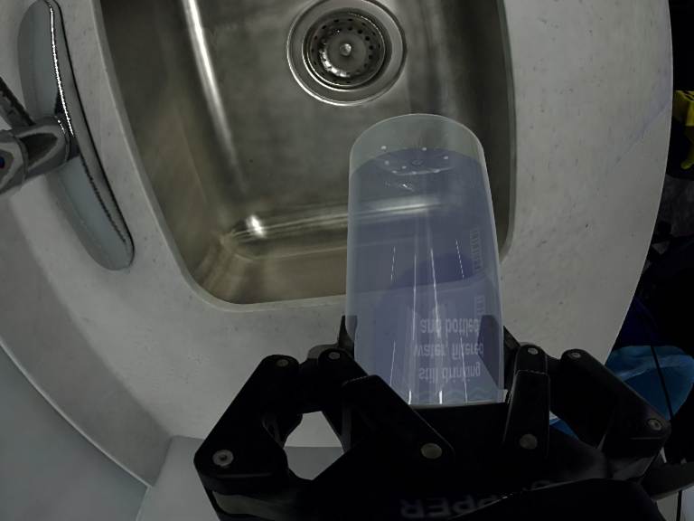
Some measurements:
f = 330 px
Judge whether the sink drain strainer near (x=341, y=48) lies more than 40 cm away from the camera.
No

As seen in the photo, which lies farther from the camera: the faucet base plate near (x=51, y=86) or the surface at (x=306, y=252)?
The surface at (x=306, y=252)

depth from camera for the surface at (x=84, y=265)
26.3 cm

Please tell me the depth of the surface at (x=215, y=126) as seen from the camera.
32.8 cm

